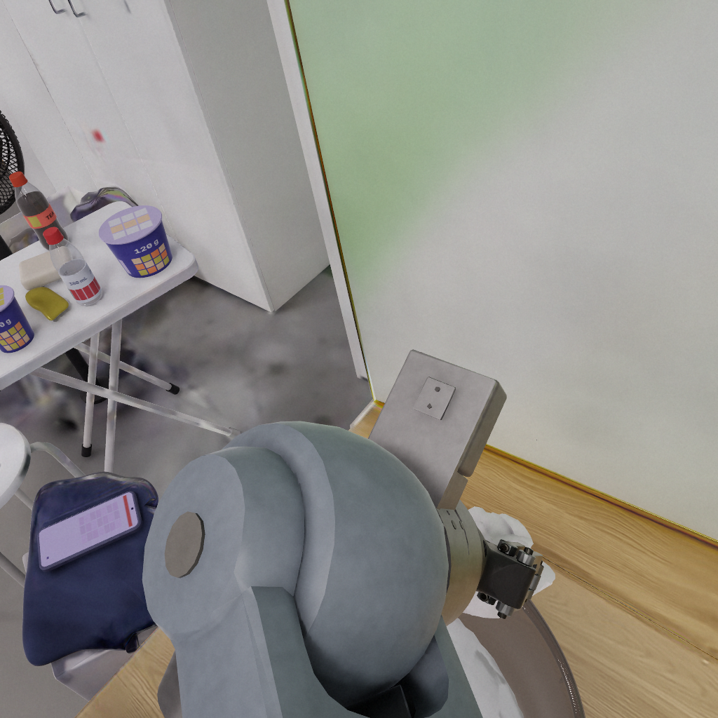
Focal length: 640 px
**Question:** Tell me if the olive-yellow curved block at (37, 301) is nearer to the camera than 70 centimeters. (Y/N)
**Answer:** N

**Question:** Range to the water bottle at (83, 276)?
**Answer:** 130.2 centimeters

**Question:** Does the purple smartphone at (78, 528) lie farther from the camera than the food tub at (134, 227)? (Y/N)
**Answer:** N

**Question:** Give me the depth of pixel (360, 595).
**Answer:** 17.7 centimeters

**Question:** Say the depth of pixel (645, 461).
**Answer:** 76.4 centimeters

